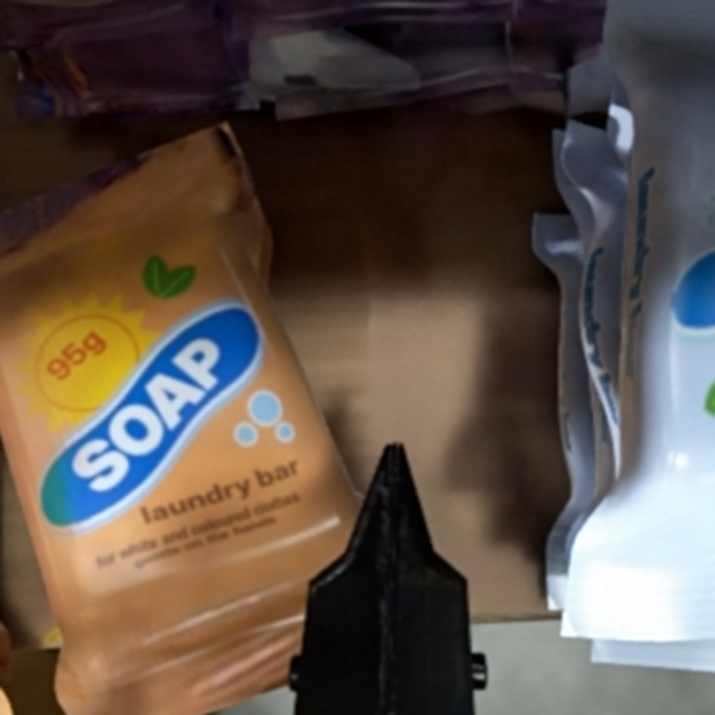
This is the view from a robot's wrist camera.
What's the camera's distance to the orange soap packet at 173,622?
Depth: 0.176 m.
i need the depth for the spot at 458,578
The camera is 0.110 m from the spot at 458,578.
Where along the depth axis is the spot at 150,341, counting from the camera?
Roughly 0.188 m.
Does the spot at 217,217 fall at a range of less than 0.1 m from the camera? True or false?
False.
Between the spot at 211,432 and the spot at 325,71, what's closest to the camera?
That would be the spot at 211,432.
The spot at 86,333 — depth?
0.190 m or so.
